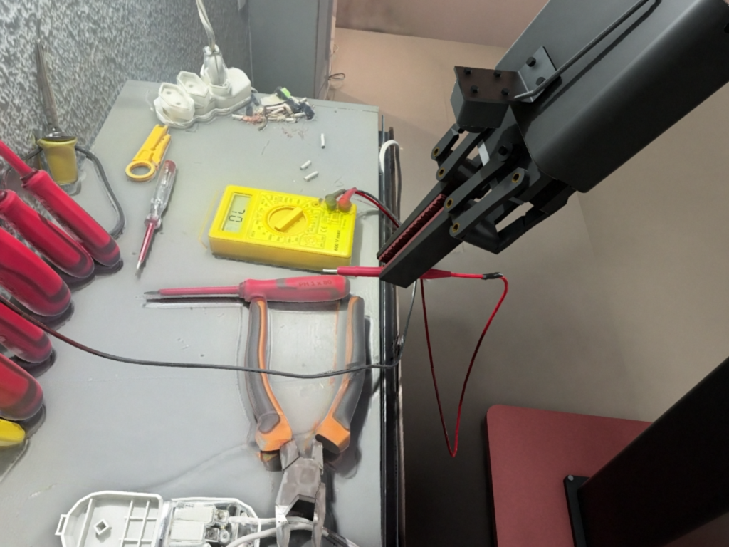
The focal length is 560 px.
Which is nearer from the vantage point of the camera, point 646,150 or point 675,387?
point 675,387

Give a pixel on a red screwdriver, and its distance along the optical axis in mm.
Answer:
(285, 288), 460 mm

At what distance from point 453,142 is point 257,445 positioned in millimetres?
237

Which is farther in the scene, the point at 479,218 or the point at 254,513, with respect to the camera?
the point at 254,513

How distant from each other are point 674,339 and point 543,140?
131.8 centimetres

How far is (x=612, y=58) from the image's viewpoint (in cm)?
24.1

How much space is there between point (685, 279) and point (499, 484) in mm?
865

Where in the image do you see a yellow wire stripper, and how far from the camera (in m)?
(154, 159), 0.562 m

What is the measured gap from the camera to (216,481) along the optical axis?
37.2 cm

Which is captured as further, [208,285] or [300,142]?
[300,142]

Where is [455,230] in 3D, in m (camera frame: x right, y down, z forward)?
(0.051, -0.024, 0.313)

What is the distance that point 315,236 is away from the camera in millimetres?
497

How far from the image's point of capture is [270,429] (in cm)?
37.6

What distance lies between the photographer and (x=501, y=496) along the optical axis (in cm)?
102.7

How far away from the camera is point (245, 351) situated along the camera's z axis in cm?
42.5

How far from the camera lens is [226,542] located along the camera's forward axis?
0.345m

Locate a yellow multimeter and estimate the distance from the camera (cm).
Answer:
[295, 238], 49.3 cm

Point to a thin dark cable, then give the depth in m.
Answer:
[40, 325], 0.305 m

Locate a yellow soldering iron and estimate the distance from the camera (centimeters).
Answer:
(60,143), 50.4 centimeters

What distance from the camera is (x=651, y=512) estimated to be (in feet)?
2.639

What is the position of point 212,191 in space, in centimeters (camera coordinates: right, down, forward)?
(-15.0, -8.1, 55.3)

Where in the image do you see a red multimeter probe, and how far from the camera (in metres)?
[360, 269], 0.384 metres

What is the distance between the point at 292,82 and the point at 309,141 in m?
1.079
